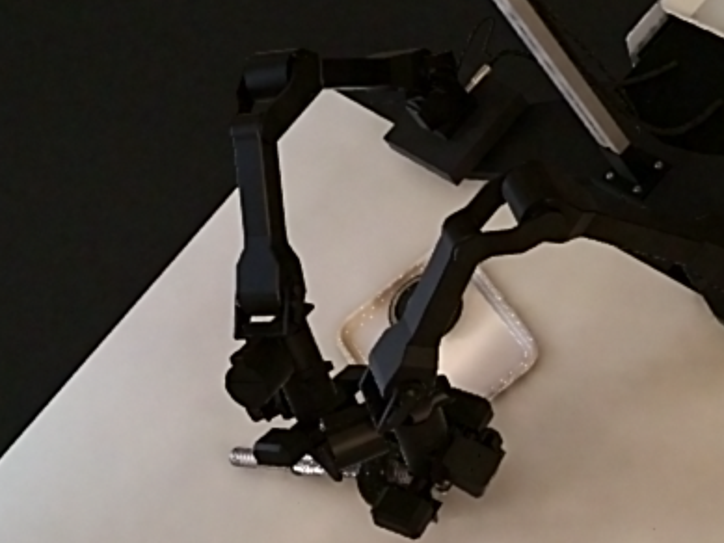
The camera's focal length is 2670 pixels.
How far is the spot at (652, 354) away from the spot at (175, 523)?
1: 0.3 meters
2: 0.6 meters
2
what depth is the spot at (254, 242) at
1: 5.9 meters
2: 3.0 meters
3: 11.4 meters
2
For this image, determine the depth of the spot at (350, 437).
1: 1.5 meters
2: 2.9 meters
2
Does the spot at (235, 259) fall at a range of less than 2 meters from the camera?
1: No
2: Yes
1
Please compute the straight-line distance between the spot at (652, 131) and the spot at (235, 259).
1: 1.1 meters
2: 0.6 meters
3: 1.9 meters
2
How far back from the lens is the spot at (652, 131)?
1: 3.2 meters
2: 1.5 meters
1
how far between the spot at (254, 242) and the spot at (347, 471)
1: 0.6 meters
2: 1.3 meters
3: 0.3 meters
3
